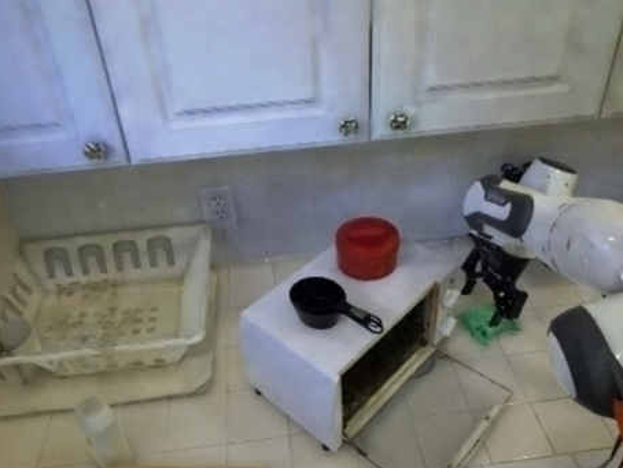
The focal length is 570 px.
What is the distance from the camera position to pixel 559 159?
53.12 inches

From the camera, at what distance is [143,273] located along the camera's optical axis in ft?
4.45

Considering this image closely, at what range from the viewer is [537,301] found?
1282 millimetres

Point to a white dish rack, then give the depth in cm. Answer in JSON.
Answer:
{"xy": [176, 331], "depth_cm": 123.8}

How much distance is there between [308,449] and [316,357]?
20.7cm

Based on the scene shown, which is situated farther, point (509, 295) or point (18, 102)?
point (509, 295)

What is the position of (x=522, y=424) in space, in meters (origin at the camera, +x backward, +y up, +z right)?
(-1.048, -0.338, 0.375)

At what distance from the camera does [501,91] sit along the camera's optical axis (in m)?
0.89

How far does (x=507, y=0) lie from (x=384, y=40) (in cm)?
18.0

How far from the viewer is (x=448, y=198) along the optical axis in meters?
1.38

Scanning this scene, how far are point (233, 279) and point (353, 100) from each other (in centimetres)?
66.1

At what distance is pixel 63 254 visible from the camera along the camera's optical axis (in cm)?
135.7

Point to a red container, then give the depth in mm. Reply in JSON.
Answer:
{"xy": [369, 244], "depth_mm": 1056}

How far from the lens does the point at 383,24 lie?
2.616 feet

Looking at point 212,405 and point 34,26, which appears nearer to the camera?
point 34,26

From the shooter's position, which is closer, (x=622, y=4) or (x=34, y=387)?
(x=622, y=4)

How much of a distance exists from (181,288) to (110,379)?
0.26m

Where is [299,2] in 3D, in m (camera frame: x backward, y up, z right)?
(-0.764, 0.318, -0.016)

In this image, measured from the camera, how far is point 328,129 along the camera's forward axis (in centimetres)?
88.9
